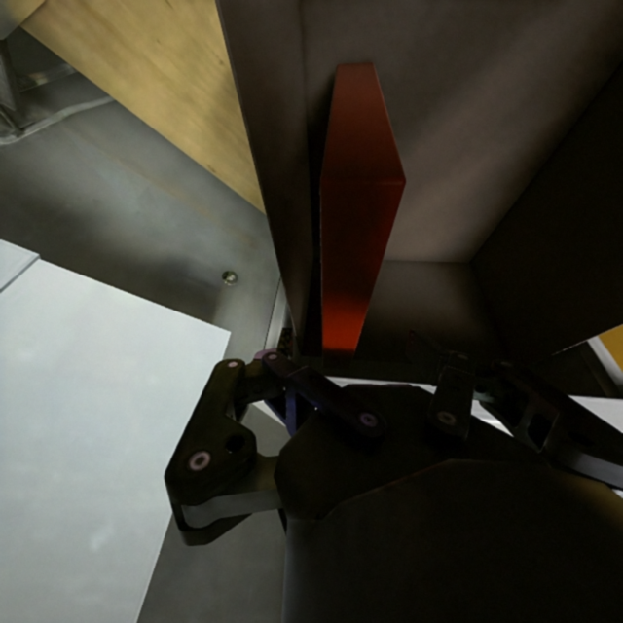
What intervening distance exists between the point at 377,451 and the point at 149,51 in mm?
844

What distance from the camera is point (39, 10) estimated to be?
1.486ft

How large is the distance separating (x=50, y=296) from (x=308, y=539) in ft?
1.938

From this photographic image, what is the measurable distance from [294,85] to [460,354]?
0.261 m

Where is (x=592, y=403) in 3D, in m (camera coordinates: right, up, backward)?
(0.249, -0.082, -0.193)

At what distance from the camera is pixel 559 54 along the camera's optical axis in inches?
8.42

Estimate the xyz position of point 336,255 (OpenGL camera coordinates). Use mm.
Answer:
(16, 36, -138)

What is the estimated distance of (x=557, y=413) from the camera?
81mm

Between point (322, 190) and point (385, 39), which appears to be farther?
point (385, 39)

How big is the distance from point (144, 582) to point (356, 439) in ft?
1.796

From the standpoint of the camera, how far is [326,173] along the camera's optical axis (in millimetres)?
103

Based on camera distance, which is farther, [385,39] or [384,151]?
[385,39]

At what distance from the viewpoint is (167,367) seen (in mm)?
467

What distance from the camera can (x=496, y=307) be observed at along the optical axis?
1.177 ft

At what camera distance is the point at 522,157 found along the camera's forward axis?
0.938ft

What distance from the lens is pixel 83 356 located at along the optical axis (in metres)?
0.391

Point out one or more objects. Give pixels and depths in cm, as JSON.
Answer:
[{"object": "red rectangular block", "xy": [361, 157], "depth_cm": 11.1}]

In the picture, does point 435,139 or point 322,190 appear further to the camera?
point 435,139
